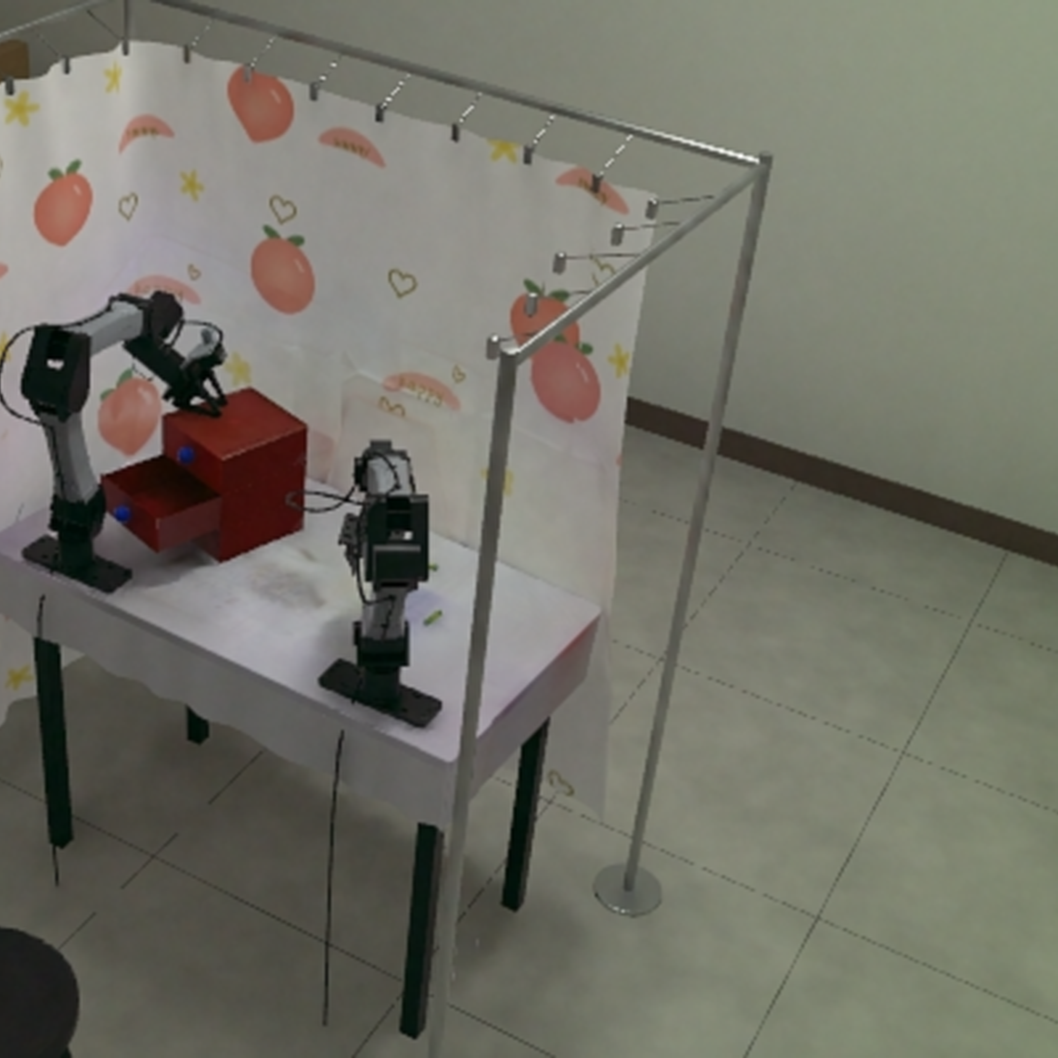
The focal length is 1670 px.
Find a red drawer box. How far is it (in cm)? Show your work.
Position in the image: (170, 493)
Edge pixels: (189, 413), (236, 557)
Apparent size = √((236 − 189)² + (557 − 413)²) = 151 px
True size ≈ 26.9 cm
Distance from the camera = focal length × true size ÷ apparent size = 1670 × 26.9 ÷ 151 = 297.5 cm
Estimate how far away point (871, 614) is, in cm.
423.6
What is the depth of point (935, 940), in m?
3.324
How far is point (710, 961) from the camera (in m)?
3.241
